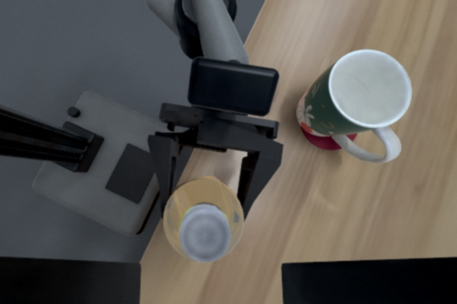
Input: Is the fingertip distance to the green white mug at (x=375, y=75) shorter than 100 mm?
(a) No (b) Yes
Output: a
Input: Is the fingertip distance to the spot at (x=316, y=122) shorter than 110 mm?
(a) No (b) Yes
Output: a
Input: Is the fingertip distance to the spot at (x=229, y=125) shorter than 70 mm?
(a) Yes (b) No
Output: b
Input: Is the fingertip distance to the spot at (x=355, y=77) shorter than 500 mm?
(a) No (b) Yes
Output: b
